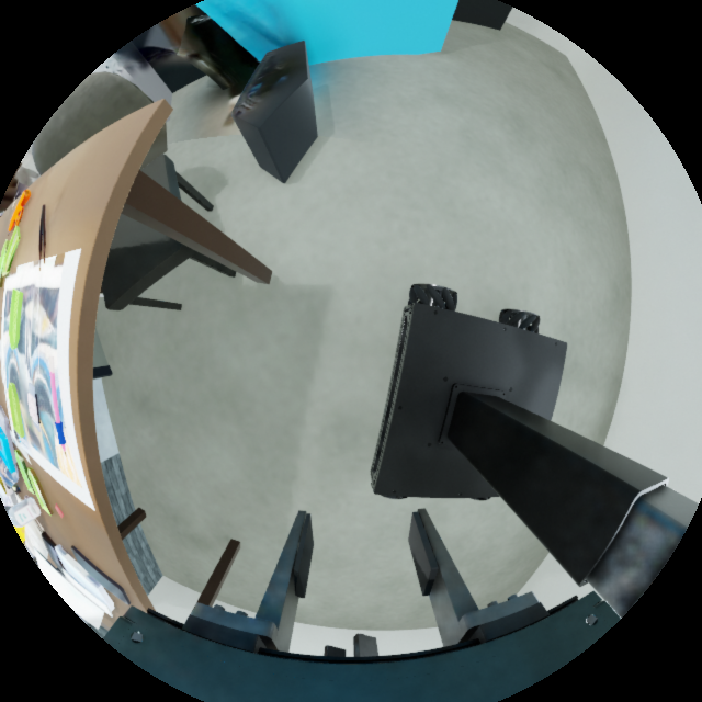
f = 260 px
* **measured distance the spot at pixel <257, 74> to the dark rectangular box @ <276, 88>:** 15.5 cm.
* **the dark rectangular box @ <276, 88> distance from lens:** 49.6 cm.
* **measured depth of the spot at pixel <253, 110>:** 50.4 cm.
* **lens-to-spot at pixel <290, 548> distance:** 8.7 cm.
